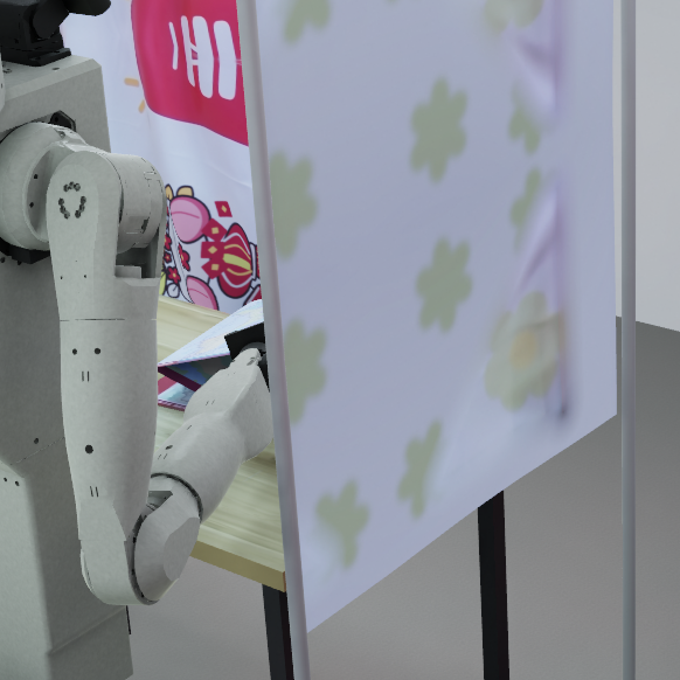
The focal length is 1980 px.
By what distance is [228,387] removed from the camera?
2.64 meters

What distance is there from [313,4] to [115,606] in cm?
89.2

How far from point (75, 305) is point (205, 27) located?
102.6 centimetres

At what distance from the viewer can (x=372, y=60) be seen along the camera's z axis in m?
2.47

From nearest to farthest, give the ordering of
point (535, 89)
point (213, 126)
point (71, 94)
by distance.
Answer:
point (71, 94), point (535, 89), point (213, 126)

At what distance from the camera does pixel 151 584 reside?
2342mm

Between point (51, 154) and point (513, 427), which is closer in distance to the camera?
point (51, 154)

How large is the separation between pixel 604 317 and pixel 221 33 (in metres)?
0.77

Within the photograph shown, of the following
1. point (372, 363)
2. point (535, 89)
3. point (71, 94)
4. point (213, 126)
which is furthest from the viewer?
point (213, 126)

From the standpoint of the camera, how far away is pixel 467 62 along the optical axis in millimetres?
2638

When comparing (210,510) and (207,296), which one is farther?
(207,296)

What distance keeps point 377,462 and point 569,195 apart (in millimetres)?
533

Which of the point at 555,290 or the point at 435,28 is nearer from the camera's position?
the point at 435,28

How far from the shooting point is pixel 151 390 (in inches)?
91.42

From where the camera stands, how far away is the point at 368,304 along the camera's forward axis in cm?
258.2

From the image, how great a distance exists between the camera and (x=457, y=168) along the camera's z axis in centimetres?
267.7

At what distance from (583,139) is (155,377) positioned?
0.89 m

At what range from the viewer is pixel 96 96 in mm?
2472

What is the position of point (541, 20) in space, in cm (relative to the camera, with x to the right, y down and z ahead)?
(28.1, -44.6, 275.4)

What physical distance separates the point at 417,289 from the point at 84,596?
61.0 cm

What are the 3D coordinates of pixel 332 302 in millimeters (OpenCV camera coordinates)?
(-10, -48, 2519)

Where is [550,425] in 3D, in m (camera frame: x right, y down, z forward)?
(0.323, 0.132, 3.023)

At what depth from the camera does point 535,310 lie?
2922 millimetres
